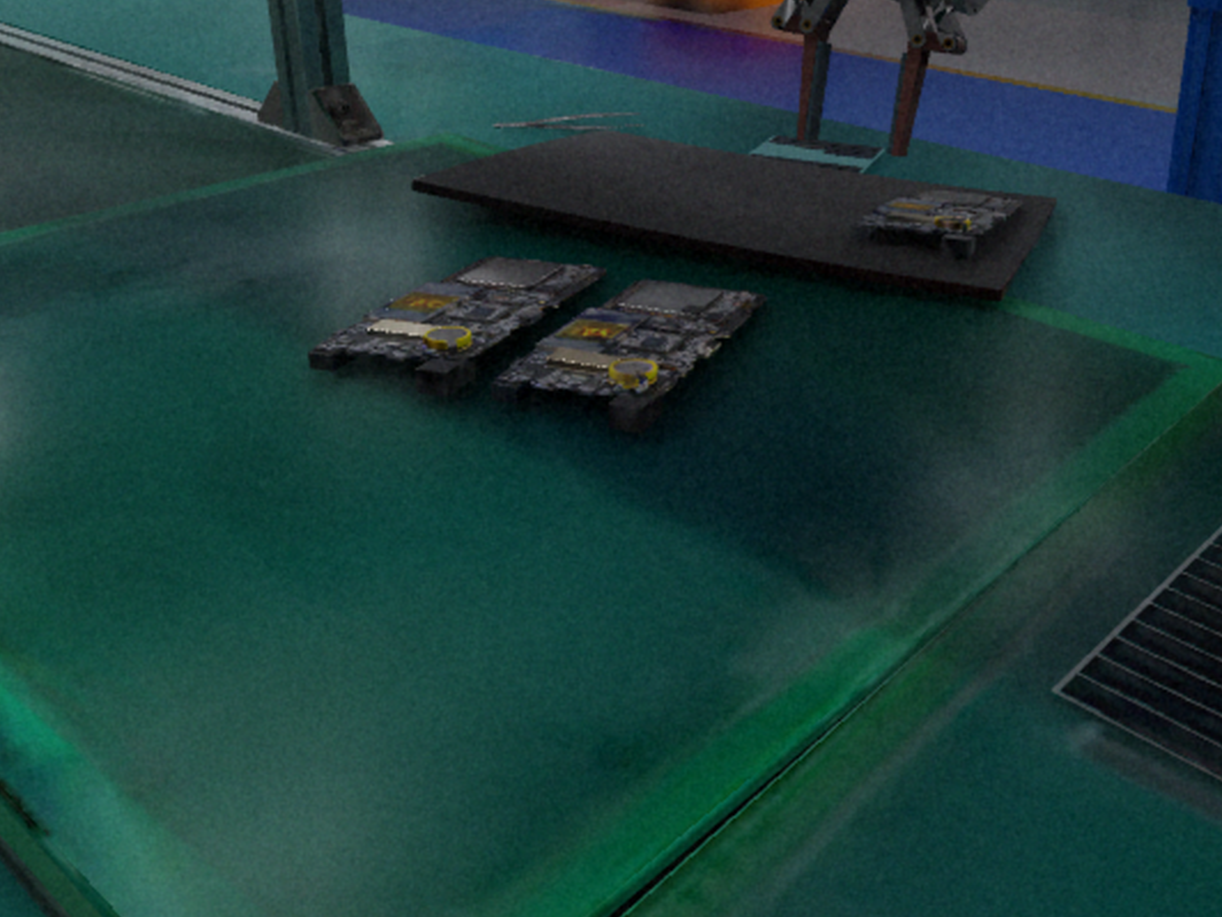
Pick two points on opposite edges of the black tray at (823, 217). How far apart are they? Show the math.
True size ≈ 35.4 cm
Edges: (459, 163), (1033, 251)
Size in pixels = √((1033 − 459)² + (251 − 163)²) = 581 px
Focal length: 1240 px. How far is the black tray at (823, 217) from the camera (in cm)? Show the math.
Distance from the camera = focal length × true size / size in pixels = 1240 × 35.4 / 581 = 75.6 cm
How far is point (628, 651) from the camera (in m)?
0.38
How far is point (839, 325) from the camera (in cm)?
61.7
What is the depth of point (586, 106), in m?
1.09
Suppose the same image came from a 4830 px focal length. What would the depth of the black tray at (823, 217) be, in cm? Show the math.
Distance from the camera = focal length × true size / size in pixels = 4830 × 35.4 / 581 = 294.3 cm
